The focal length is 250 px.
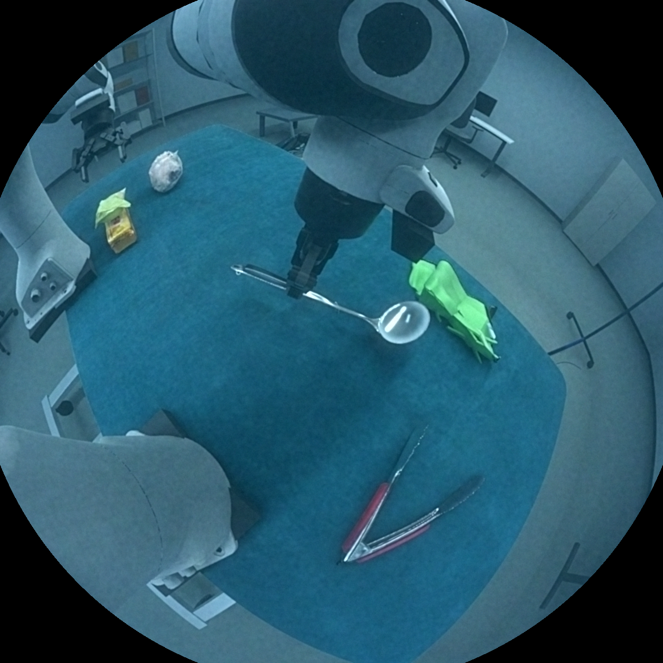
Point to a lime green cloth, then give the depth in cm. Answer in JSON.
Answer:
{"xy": [462, 312], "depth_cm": 38.4}

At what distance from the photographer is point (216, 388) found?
0.938 ft

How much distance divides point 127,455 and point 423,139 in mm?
289

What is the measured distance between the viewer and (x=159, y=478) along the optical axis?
0.124 metres

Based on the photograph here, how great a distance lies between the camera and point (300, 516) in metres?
0.234

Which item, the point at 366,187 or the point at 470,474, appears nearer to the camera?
the point at 366,187

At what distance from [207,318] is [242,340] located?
6.6 cm

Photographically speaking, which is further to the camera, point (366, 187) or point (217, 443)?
point (217, 443)

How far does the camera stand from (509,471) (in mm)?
285

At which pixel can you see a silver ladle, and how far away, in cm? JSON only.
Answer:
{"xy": [393, 327], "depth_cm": 34.2}

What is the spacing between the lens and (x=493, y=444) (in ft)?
0.998

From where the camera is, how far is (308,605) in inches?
6.78

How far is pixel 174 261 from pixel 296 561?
488mm

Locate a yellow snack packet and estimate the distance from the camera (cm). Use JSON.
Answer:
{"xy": [123, 238], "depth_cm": 33.3}

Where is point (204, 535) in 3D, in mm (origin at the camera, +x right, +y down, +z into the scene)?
(-108, 173, 138)

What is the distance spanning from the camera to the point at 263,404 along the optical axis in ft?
0.945

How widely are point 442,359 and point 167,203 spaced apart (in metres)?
0.645

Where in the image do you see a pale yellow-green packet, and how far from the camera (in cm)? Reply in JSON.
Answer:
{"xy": [109, 211], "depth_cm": 30.1}

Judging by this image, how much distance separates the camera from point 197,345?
1.002ft

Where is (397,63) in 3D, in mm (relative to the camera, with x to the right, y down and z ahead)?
(23, -94, 47)

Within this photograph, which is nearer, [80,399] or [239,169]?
[239,169]
